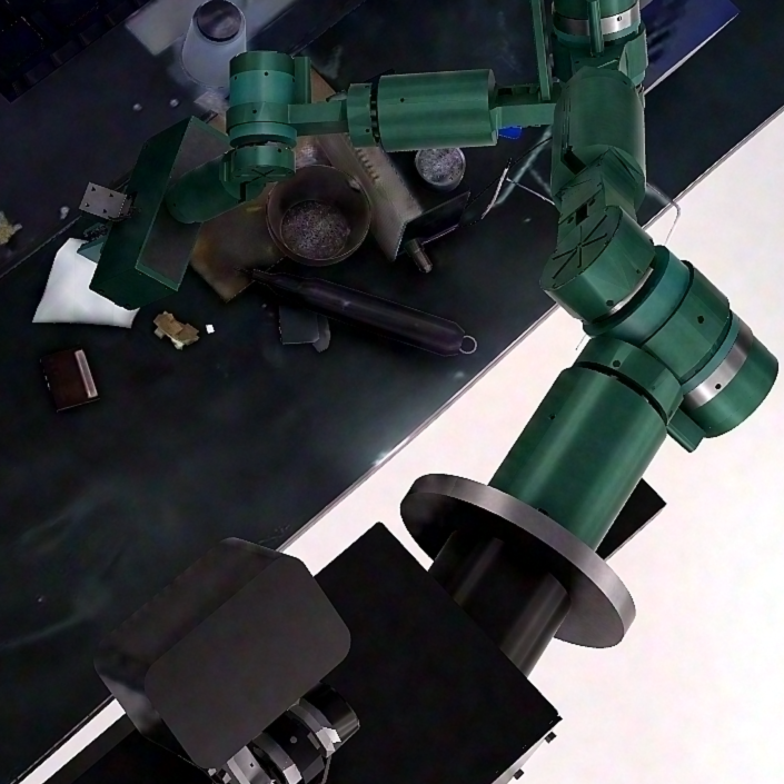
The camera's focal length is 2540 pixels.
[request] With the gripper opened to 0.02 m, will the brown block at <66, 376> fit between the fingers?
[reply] no
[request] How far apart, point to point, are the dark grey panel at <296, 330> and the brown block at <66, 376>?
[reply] 0.21 m
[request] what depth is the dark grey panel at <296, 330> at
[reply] 2.32 m
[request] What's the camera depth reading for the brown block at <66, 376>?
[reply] 2.27 m
